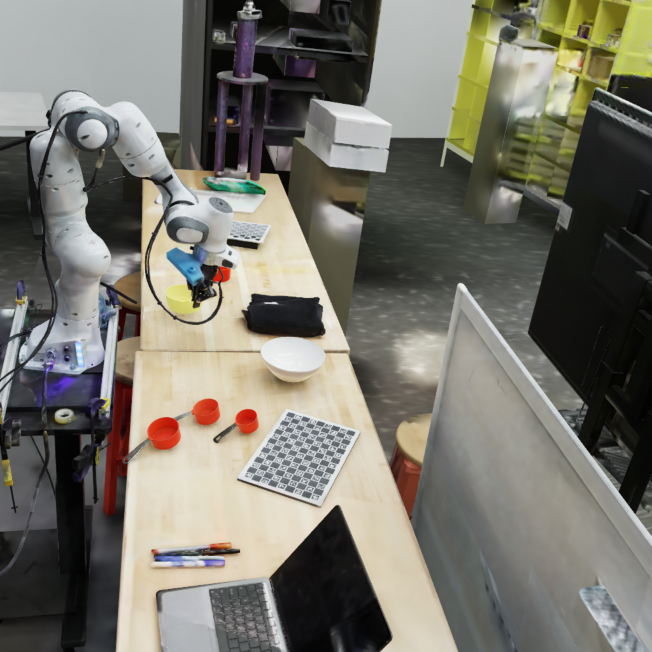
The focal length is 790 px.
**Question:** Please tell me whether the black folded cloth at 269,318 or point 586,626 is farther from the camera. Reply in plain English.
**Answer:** The farther one is the black folded cloth at 269,318.

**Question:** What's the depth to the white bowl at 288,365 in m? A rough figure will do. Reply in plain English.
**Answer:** Close to 2.2 m.

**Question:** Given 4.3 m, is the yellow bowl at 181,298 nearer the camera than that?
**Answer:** yes

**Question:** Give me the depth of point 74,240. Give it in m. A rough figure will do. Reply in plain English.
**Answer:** Close to 1.9 m.

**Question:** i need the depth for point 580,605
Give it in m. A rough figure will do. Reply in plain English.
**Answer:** The depth is 1.3 m.

